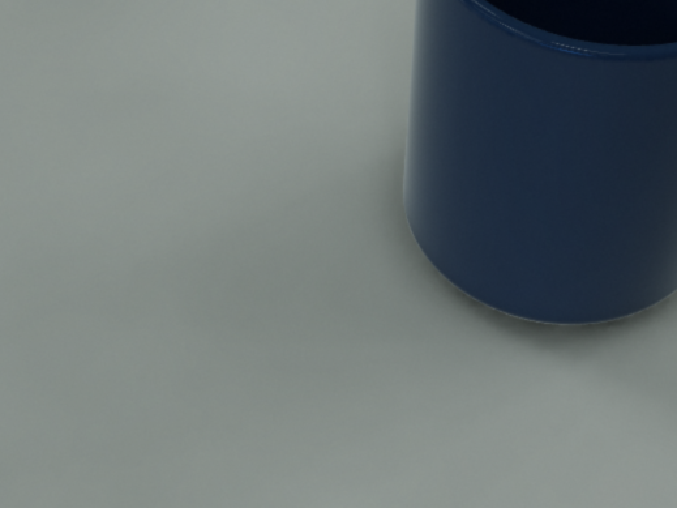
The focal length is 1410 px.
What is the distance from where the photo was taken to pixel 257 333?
34.8 cm

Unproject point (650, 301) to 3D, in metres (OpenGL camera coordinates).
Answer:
(0.076, -0.011, -0.343)

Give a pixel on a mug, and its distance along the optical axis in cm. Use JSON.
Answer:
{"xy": [585, 98], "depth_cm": 28.3}

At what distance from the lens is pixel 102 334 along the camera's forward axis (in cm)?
34.8

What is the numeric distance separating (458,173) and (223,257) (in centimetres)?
7.4

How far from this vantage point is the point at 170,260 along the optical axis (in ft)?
1.188

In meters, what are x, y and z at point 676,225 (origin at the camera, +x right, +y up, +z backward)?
(0.076, 0.006, -0.321)

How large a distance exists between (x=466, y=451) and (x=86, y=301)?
10.3cm

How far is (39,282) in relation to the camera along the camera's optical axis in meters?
0.358

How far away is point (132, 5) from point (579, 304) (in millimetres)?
170

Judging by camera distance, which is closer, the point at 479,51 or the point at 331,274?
the point at 479,51

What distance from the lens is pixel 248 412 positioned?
334mm

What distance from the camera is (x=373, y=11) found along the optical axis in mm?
421

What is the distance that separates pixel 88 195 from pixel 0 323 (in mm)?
45

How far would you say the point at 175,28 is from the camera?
1.364ft

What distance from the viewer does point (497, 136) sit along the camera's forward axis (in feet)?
0.989

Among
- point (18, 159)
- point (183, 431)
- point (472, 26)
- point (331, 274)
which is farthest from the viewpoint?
point (18, 159)

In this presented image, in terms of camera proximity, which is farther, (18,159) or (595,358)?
(18,159)
